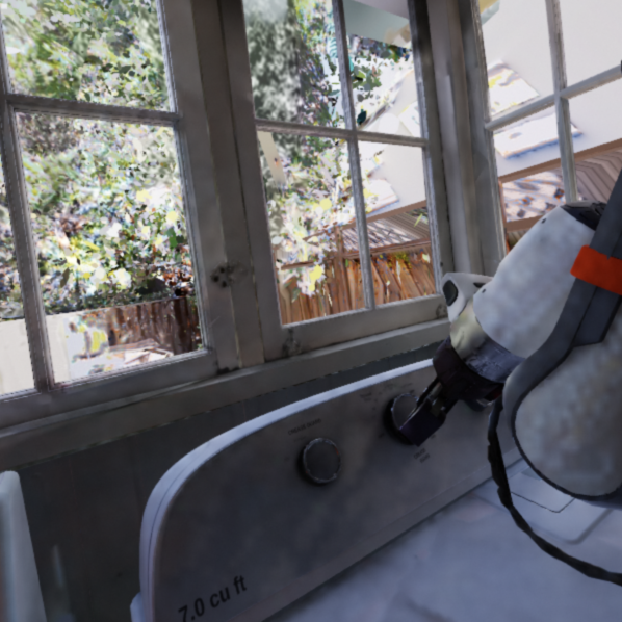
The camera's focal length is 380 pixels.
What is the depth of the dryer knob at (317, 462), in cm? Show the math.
True size: about 5.4 cm
Opposite edges: (297, 462), (341, 462)
Size in the image = 341 - 297 = 44 px
Depth = focal length * true size / size in the image = 380 * 5.4 / 44 = 46.6 cm
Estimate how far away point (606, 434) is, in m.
0.205
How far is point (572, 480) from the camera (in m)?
0.222
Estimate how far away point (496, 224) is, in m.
1.006
